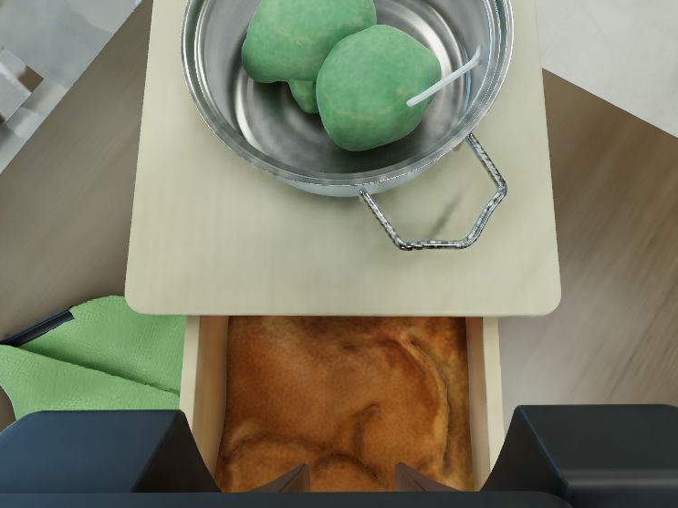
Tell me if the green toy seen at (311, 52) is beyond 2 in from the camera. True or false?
True

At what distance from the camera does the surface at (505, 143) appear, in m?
0.149 m

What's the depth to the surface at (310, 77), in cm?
14.0 cm

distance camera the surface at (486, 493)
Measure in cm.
3.7 cm

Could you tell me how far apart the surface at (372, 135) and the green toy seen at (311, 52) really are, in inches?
1.3 in

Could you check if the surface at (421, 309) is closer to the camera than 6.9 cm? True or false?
False

